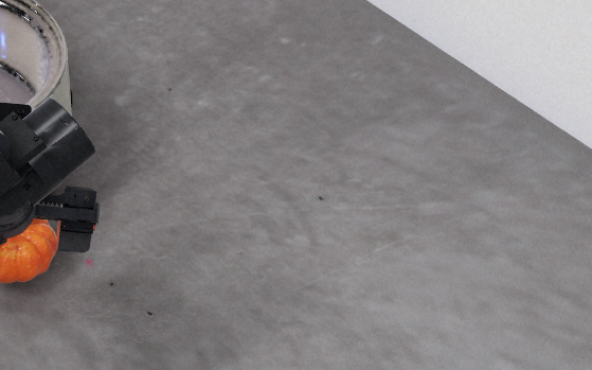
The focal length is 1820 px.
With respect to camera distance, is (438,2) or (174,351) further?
(438,2)

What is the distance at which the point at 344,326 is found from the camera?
1776mm

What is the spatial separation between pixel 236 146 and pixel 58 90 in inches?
9.13

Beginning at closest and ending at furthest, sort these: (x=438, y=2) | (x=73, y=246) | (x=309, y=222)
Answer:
(x=73, y=246) < (x=309, y=222) < (x=438, y=2)

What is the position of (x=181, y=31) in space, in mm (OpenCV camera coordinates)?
(-129, -174, 2064)

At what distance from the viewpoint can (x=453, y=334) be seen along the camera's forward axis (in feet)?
5.85

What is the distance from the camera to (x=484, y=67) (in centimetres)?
206.0

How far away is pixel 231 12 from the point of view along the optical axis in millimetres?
2096

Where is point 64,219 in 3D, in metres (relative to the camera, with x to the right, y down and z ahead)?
(-0.208, 0.031, 1.640)

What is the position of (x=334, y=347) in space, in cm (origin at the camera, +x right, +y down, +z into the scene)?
(3.7, 15.6, 175.5)

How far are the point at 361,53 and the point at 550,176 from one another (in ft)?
0.88

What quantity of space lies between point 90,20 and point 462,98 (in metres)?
0.43

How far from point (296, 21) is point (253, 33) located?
55 mm

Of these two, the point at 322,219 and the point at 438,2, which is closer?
the point at 322,219

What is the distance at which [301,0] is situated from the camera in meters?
2.12

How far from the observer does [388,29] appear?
2.10 m

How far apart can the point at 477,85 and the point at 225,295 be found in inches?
17.20

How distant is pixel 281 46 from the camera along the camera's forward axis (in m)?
2.06

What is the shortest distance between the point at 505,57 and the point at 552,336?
1.232 feet

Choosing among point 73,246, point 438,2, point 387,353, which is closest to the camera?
point 73,246

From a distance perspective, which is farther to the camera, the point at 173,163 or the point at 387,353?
the point at 173,163

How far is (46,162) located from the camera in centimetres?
152.2

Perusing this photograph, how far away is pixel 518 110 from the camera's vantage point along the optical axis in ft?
6.64
